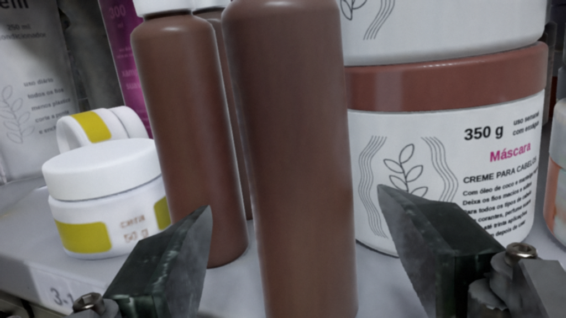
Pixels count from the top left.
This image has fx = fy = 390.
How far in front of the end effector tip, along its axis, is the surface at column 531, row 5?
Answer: 0.012 metres.
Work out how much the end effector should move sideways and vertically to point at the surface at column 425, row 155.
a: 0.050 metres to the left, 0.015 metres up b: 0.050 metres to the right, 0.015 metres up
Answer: b
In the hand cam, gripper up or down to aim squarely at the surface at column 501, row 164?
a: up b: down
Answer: a
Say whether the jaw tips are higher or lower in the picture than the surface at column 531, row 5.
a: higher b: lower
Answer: b
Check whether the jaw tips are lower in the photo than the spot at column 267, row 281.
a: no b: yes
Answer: a
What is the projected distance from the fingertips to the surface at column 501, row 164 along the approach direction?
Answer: 0.006 metres.
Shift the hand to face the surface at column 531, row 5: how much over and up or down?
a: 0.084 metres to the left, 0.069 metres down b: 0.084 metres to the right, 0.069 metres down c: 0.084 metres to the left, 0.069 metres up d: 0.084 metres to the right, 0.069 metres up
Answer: d
